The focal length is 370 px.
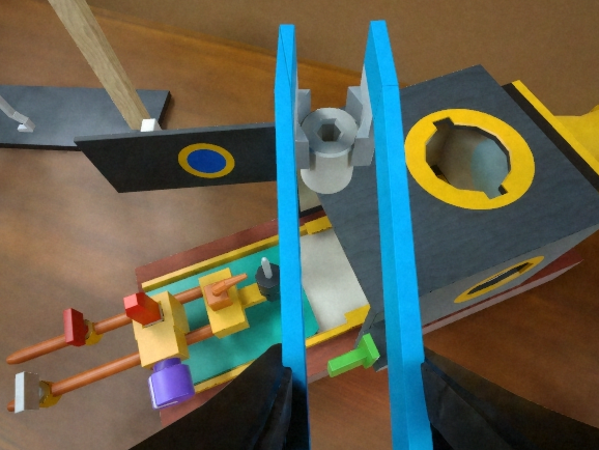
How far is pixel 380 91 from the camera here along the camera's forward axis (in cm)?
8.9

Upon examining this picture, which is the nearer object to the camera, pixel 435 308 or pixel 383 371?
pixel 435 308

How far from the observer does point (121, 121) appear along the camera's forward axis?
46.9 centimetres

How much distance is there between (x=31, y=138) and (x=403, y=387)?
21.55 inches

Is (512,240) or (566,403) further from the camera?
(566,403)

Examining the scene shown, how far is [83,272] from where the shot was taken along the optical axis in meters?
0.386

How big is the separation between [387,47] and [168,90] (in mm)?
465

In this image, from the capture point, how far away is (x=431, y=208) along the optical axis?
208 mm

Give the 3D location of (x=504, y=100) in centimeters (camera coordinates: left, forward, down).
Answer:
(-13.8, 24.5, -8.4)

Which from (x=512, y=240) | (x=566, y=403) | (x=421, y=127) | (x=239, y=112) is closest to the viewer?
(x=512, y=240)

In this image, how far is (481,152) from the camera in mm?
285

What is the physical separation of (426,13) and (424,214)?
0.314m

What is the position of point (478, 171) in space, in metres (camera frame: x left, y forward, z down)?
(-0.146, 0.296, -0.043)

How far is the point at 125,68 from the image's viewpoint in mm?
534

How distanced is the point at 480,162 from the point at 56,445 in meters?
0.419

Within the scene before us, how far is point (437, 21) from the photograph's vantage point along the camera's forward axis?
41.0cm

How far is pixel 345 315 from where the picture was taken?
0.290m
